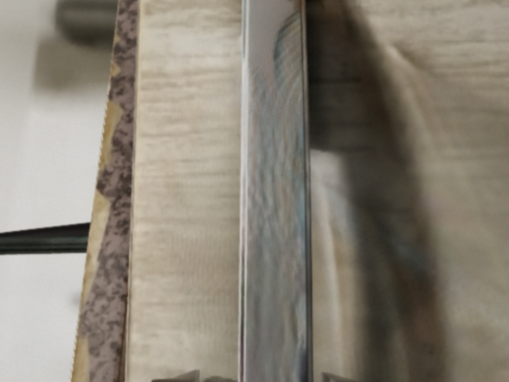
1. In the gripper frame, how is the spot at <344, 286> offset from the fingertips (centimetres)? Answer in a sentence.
Go 3 cm right, 3 cm up and 1 cm forward.
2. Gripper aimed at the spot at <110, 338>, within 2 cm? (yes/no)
no
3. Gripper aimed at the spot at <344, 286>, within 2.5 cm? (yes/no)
no
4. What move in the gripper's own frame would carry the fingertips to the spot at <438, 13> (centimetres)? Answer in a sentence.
The TCP reaches the spot at <438, 13> after a tool-frame translation of 7 cm right, 13 cm up and 4 cm forward.
